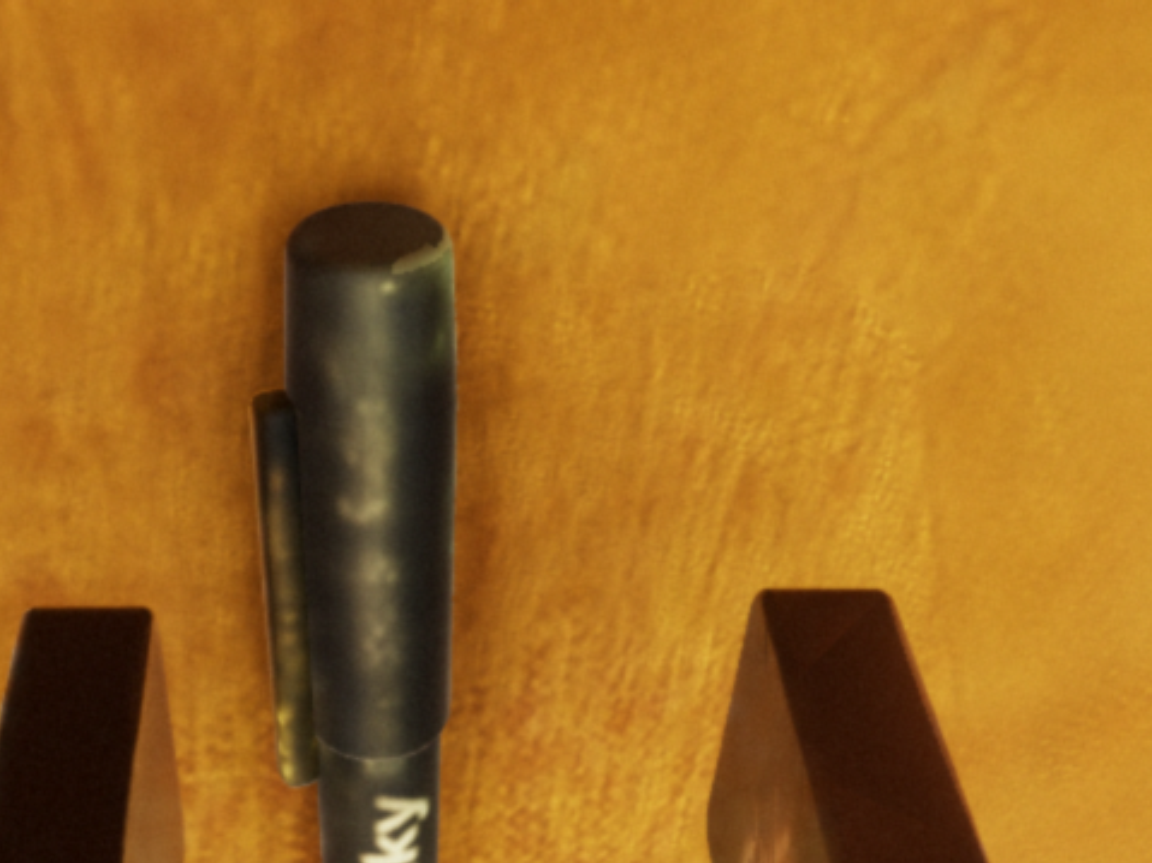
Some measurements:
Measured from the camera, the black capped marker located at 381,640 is 6 in away.
